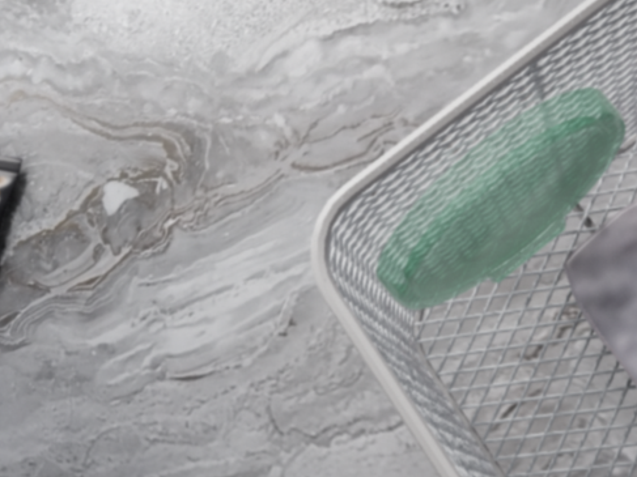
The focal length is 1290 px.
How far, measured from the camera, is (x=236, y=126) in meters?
0.712

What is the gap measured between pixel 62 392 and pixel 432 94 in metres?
0.258

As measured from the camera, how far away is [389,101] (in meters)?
0.694

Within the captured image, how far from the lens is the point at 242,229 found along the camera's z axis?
699mm

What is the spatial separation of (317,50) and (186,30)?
7.9 cm

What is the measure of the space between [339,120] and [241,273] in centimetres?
9.9

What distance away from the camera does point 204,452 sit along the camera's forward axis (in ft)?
2.224

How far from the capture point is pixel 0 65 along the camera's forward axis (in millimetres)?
755

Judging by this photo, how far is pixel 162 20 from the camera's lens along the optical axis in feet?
2.416

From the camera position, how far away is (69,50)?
29.39 inches

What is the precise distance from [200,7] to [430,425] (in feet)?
1.626

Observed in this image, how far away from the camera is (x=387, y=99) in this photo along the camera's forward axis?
695 millimetres

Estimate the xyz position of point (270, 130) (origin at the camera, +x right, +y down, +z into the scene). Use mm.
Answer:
(-27, -60, 707)

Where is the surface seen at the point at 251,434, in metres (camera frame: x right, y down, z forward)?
(-0.035, 0.102, 0.674)
